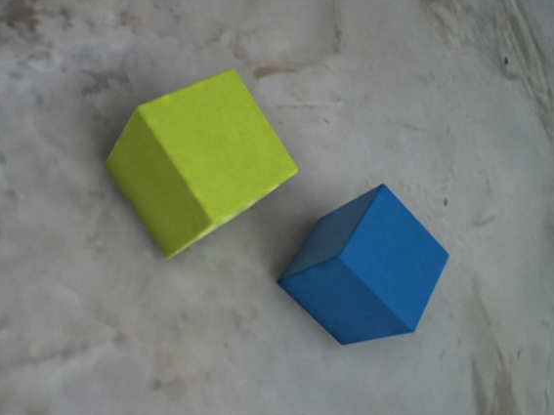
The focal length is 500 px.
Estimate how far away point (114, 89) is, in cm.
13.6
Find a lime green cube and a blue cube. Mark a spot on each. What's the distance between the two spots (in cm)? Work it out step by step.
Lime green cube: at (170, 159), depth: about 10.6 cm
Blue cube: at (377, 265), depth: about 12.7 cm
Difference across the image: about 5.4 cm
Depth difference = 12.7 - 10.6 = 2.1 cm
Straight-line distance = sqrt(difference across the image^2 + depth difference^2) = sqrt(5.4^2 + 2.1^2) = 5.8 cm
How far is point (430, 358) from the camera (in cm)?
17.0
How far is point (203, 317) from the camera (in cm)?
13.3
